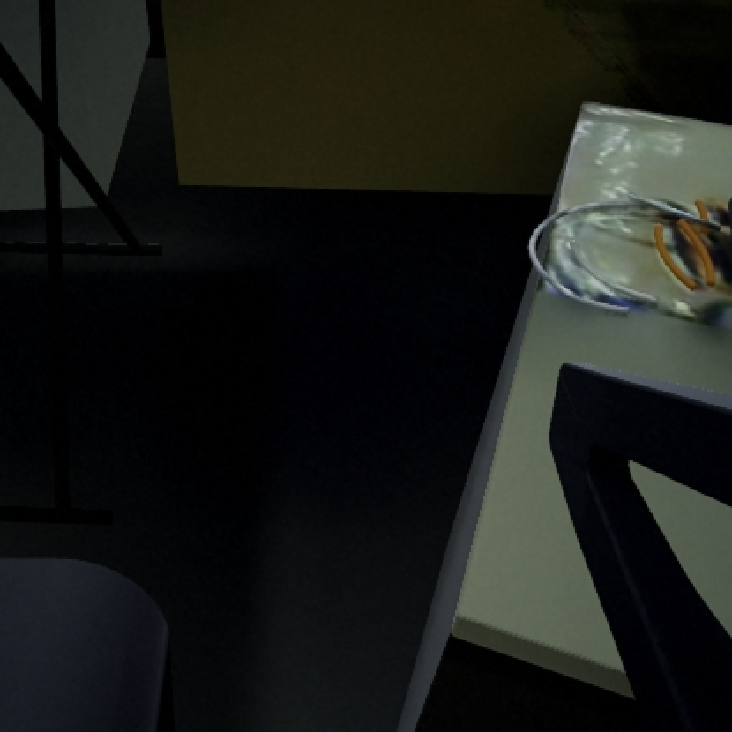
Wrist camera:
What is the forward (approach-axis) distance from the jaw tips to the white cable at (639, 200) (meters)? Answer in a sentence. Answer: Only counting the approach direction, the white cable at (639, 200) is forward of the fingertip plane by 0.362 meters.
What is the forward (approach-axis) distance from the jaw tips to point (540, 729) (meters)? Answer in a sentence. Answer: Only counting the approach direction, point (540, 729) is forward of the fingertip plane by 0.140 meters.
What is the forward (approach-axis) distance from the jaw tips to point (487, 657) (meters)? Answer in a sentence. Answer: Only counting the approach direction, point (487, 657) is forward of the fingertip plane by 0.133 meters.
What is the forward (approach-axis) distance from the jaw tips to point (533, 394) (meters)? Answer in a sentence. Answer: Only counting the approach direction, point (533, 394) is forward of the fingertip plane by 0.230 meters.
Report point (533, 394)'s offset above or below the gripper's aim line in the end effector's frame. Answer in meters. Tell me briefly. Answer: Move the gripper 0.133 meters down.
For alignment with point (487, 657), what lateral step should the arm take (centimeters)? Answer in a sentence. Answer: To line the gripper up with point (487, 657), it needs to move 9.6 centimeters to the right.
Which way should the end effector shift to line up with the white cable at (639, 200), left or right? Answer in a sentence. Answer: In this image, the white cable at (639, 200) sits on the gripper's right.
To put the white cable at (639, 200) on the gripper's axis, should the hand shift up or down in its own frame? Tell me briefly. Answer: Go down.
